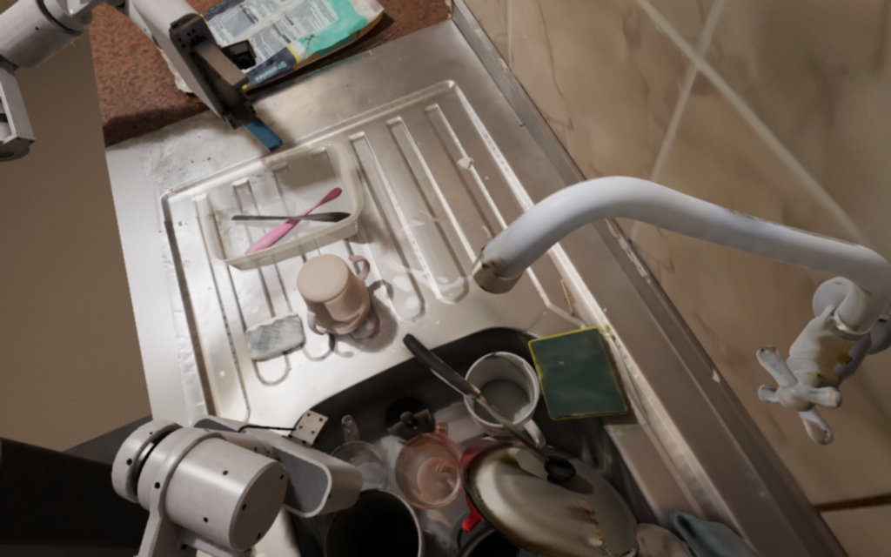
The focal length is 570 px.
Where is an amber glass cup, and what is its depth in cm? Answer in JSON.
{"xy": [414, 469], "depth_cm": 75.1}
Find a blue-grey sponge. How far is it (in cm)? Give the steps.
Position in the image: (269, 336)
Edge pixels: (247, 346), (300, 325)
Apparent span = √((300 − 247)² + (346 − 325)²) = 57 px
True span ≈ 7.4 cm
Depth = focal length × true span / apparent span = 570 × 7.4 / 57 = 74.0 cm
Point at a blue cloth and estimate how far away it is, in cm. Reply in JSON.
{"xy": [702, 538], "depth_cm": 58.0}
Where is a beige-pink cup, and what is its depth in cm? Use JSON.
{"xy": [335, 284], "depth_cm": 68.3}
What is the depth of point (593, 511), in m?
0.629
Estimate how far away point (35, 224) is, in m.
2.015
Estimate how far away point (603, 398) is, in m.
0.664
